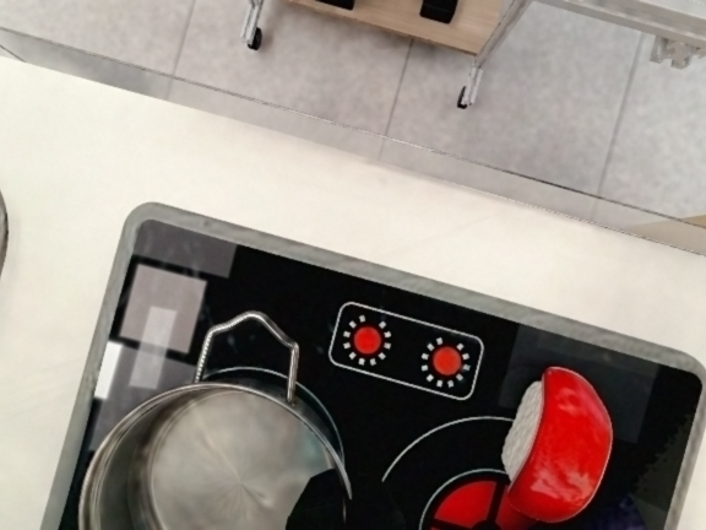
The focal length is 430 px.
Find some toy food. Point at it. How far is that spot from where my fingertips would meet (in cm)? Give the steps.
Where the fingertips would meet: at (346, 497), depth: about 16.5 cm
Toy food: at (568, 445), depth: about 16.2 cm
Forward = object depth - fingertip depth = 16.2 - 16.5 = -0.3 cm
Right of the fingertips: about 8.4 cm
Down from the fingertips: about -2.2 cm
Straight-line distance = sqrt(forward^2 + right^2 + down^2) = sqrt((-0.3)^2 + 8.4^2 + (-2.2)^2) = 8.7 cm
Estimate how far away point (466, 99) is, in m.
0.80
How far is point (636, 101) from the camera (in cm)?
88.2
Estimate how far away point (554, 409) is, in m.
0.17
